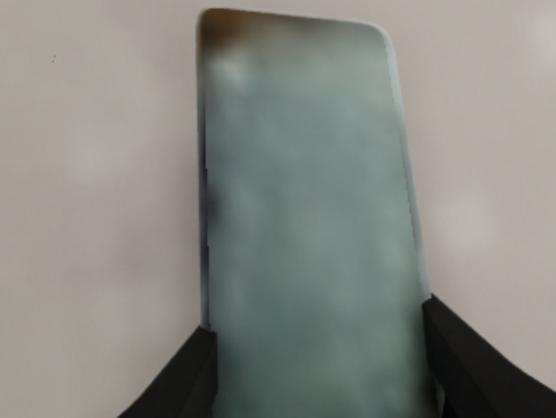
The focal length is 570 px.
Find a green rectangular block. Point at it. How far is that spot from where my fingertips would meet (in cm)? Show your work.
Where the fingertips would meet: pixel (320, 325), depth ~ 11.6 cm
Green rectangular block: pixel (319, 107), depth ~ 11.1 cm
Ahead = object depth - fingertip depth = 11.1 - 11.6 = -0.5 cm
Right of the fingertips ~ 0.0 cm
Down from the fingertips ~ -4.3 cm
Distance = sqrt(ahead**2 + right**2 + down**2) = sqrt((-0.5)**2 + 0.0**2 + (-4.3)**2) = 4.3 cm
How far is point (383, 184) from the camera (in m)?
0.108
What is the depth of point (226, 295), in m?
0.104
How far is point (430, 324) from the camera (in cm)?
9.6
